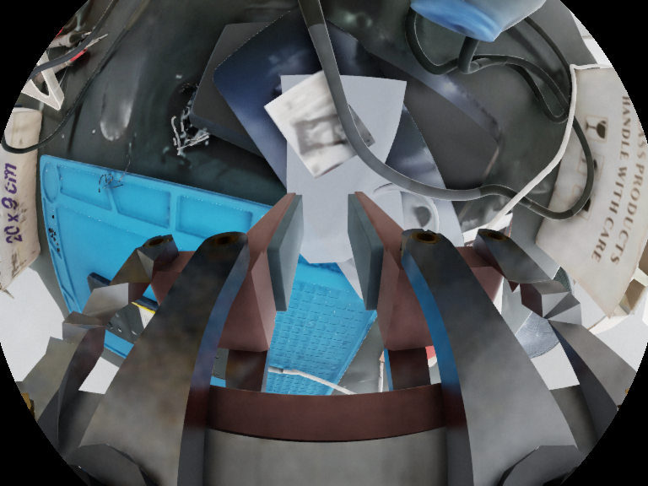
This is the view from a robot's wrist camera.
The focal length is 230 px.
Operator: in gripper-cam coordinates, is the surface at <444, 148> an up move or a down move?
Robot: up
Operator: With a tolerance of 2 centimetres, is the gripper pointed at the surface at <323, 110>?
Robot: no
Operator: Which gripper-frame move puts the fingers right at the surface at <128, 210>?
Robot: left by 14.2 centimetres; up by 0.2 centimetres; forward by 1.9 centimetres
Operator: How big is the sideways gap from the hand to the surface at <444, 148>, and which way?
Robot: right by 6.5 centimetres
Operator: How far must you still advance to be level with the surface at <444, 148>?
Robot: roughly 1.6 centimetres
Operator: Forward distance along the gripper's pointing direction, fingertips to the surface at <323, 110>?
Robot: roughly 1.0 centimetres
